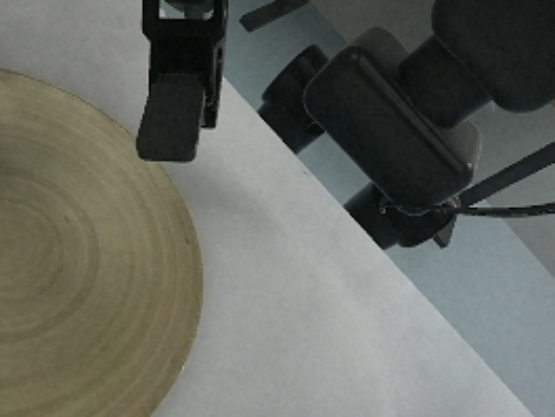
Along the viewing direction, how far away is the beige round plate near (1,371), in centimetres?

~27.5 cm

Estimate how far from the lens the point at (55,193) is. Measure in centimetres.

~35.5 cm

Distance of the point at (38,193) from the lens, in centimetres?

~34.7 cm

